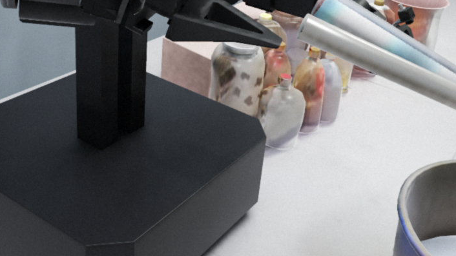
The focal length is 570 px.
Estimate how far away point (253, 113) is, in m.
1.861
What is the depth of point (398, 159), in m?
1.899
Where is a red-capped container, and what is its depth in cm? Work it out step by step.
Location: (287, 113)
Edges: (277, 148), (284, 73)
Apparent span = sqrt((284 - 277)^2 + (148 - 73)^2) = 75 px
Physical span: about 24.7 cm
Distance = focal length * physical span / apparent span = 570 * 24.7 / 75 = 187.7 cm
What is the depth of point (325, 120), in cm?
206.7
